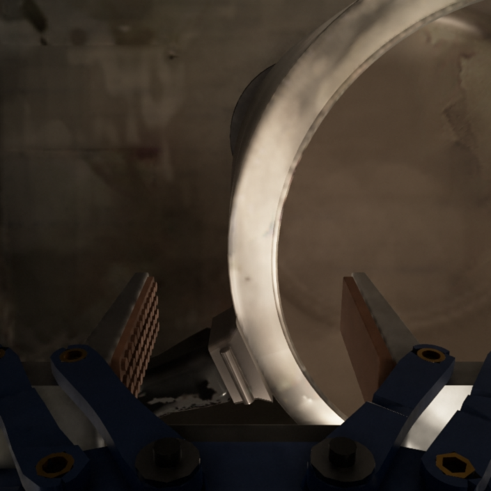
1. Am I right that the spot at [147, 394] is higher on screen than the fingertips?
no
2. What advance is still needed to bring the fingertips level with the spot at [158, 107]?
23.2 centimeters
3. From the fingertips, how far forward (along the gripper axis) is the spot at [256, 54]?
23.5 centimeters
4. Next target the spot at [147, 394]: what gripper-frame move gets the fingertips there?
4.4 centimeters left; 5.9 centimeters down; 2.9 centimeters forward
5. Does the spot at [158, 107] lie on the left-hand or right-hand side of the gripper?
left
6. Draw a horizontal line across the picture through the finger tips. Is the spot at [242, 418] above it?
no
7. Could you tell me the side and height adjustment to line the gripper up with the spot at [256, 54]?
0.6 centimeters right; 7.9 centimeters up
